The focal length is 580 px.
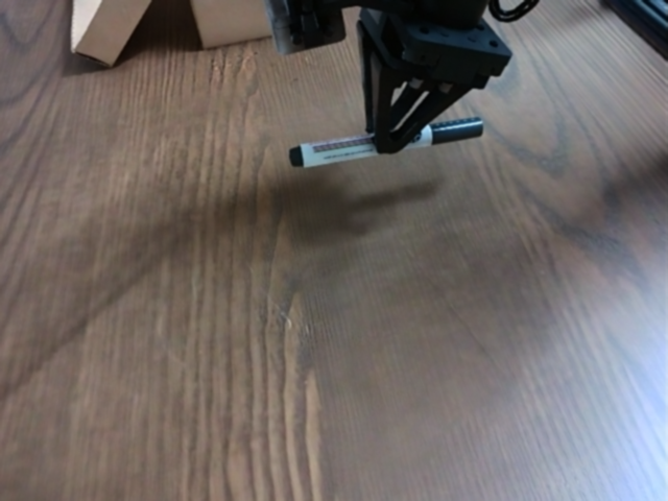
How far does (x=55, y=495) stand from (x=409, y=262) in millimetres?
254

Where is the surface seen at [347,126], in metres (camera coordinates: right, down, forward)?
(0.011, -0.109, 0.510)

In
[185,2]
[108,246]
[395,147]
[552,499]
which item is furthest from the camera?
[185,2]

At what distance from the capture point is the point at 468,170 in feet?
1.52

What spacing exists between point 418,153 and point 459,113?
67 millimetres

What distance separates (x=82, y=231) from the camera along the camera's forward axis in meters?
0.44

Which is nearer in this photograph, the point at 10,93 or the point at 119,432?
the point at 119,432

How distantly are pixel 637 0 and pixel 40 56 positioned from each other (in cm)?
62.6

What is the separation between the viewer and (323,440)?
1.058 ft

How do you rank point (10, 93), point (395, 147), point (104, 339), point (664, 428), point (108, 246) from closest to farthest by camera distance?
point (664, 428), point (104, 339), point (395, 147), point (108, 246), point (10, 93)

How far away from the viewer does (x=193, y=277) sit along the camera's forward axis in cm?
40.7

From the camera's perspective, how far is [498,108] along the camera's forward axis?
20.24 inches

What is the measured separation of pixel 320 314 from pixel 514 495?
0.15 metres

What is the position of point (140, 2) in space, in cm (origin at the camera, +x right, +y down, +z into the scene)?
(-18.6, -23.8, 55.8)

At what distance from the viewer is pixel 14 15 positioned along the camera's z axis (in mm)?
693

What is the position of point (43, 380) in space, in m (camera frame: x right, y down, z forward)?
(-0.180, 0.080, 0.359)

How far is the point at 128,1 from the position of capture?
55.3cm

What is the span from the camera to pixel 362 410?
333mm

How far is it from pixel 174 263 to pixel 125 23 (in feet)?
0.95

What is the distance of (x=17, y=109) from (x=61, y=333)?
11.41 inches

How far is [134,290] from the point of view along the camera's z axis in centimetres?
40.2

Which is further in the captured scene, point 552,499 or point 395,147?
point 395,147
